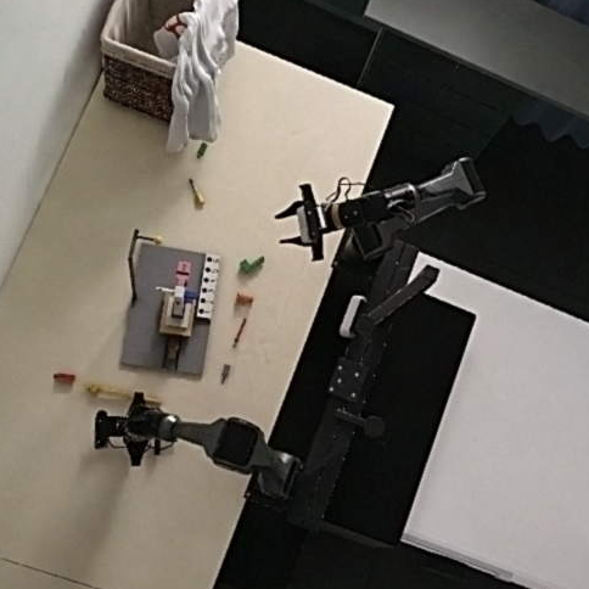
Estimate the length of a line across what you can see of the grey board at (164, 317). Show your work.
True span: about 29.8 cm
Endpoints: (157, 368), (175, 248)
Span in pixels = sqrt((175 - 157)^2 + (368 - 248)^2) = 121 px
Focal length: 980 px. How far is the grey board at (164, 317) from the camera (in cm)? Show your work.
Depth = focal length * true span / span in pixels = 980 * 29.8 / 121 = 241.4 cm
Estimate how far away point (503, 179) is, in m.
3.461
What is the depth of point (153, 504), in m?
2.277
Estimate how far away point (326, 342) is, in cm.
255.2
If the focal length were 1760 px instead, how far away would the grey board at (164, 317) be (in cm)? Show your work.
Depth = focal length * true span / span in pixels = 1760 * 29.8 / 121 = 433.5 cm
